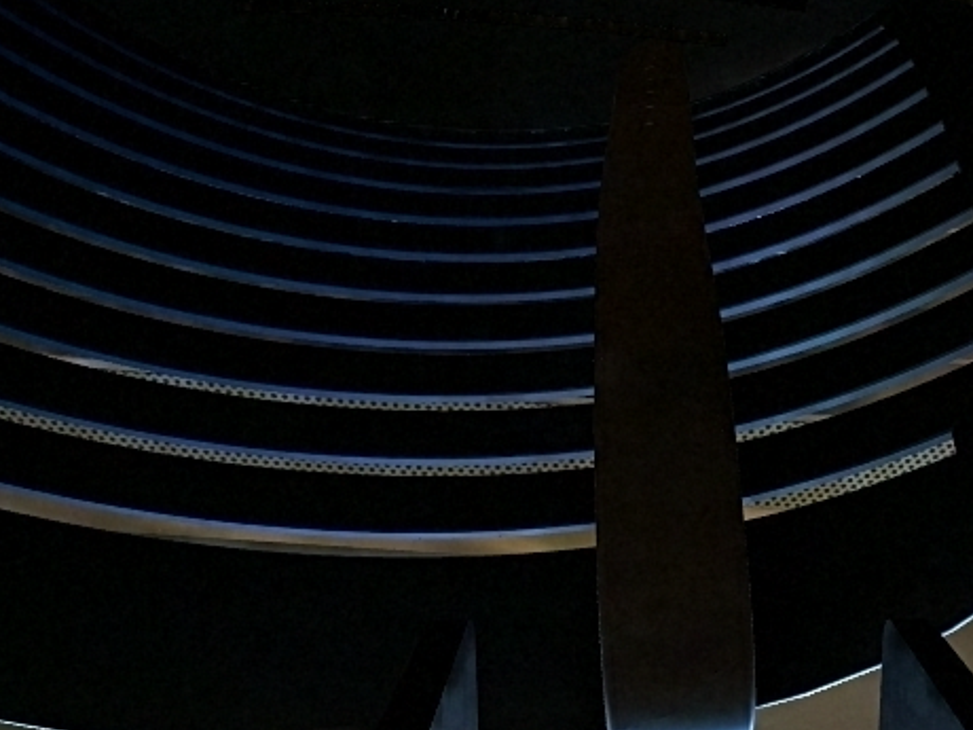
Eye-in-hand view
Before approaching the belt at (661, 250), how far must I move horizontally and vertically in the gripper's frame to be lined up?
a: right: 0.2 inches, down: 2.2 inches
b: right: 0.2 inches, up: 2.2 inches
b: right: 0.2 inches, up: 2.2 inches
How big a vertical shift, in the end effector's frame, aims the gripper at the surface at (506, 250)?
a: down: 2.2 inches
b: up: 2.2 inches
b: up: 2.2 inches
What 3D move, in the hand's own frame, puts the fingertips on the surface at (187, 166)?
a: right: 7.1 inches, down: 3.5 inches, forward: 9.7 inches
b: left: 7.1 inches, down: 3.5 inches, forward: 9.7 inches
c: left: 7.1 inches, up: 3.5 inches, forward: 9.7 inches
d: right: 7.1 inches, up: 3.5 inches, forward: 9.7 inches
c: left: 7.1 inches, up: 3.5 inches, forward: 9.7 inches
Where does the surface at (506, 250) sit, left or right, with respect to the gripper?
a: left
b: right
a: left
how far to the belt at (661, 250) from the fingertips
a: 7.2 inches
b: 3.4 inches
a: 7.2 inches
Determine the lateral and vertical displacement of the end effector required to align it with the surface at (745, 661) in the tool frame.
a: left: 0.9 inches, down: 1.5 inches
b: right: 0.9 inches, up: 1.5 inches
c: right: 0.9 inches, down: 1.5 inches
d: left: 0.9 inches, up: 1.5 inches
c: right: 0.9 inches, down: 1.5 inches
